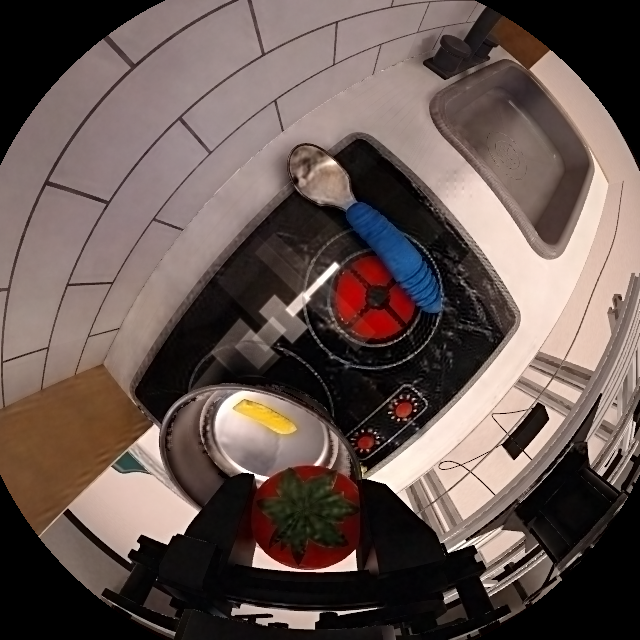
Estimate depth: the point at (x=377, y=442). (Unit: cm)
Roughly 16.1 centimetres.
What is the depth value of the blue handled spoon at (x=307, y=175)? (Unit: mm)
That's 134 millimetres.
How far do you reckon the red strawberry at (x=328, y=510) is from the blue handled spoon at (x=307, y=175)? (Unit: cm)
roughly 16.6 centimetres
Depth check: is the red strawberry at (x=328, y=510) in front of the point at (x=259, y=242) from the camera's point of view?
Yes
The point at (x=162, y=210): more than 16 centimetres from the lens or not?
No
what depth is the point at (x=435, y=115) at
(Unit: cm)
Close to 12.6 centimetres.
